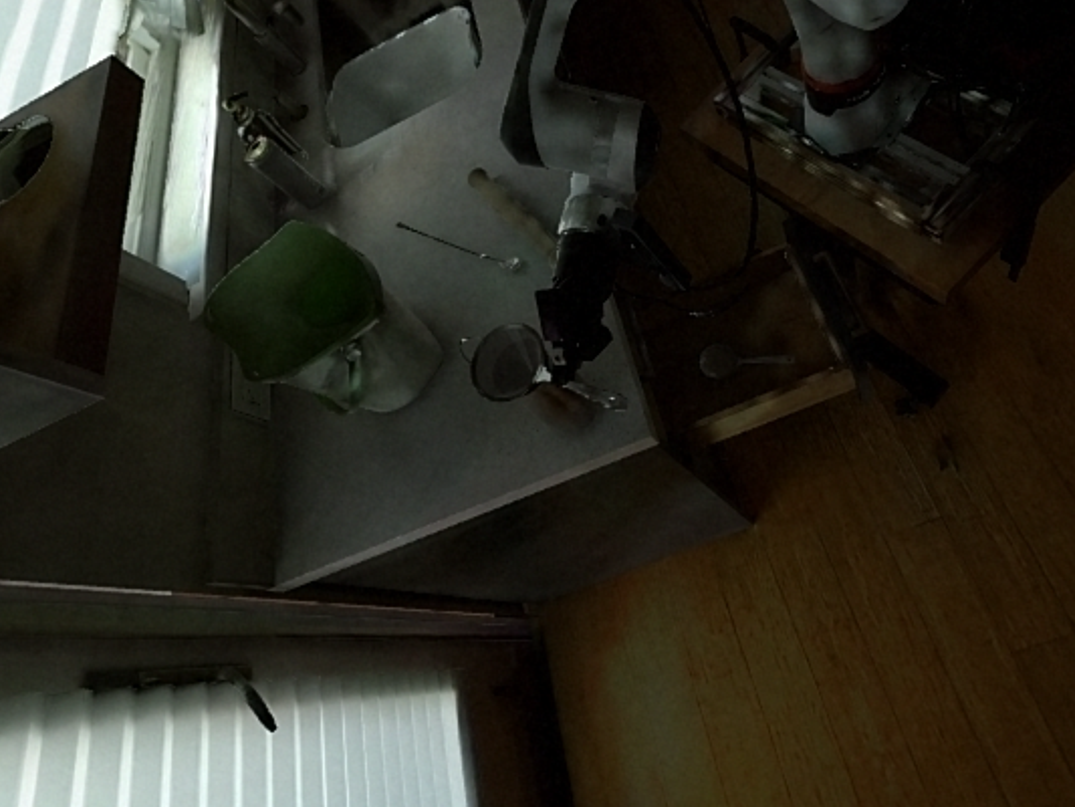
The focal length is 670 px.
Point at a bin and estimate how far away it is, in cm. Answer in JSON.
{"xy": [321, 339], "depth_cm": 86.3}
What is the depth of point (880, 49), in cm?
100.4
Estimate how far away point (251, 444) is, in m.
1.072
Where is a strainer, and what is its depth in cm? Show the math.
Position in the image: (497, 364)
Edge pixels: (494, 329), (520, 395)
Size in the image = sqrt((520 - 494)^2 + (395 - 329)^2) = 71 px
Actual size ≈ 8.7 cm
Depth = focal length * actual size / size in the image = 670 * 8.7 / 71 = 82.1 cm
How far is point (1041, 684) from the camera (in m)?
1.372
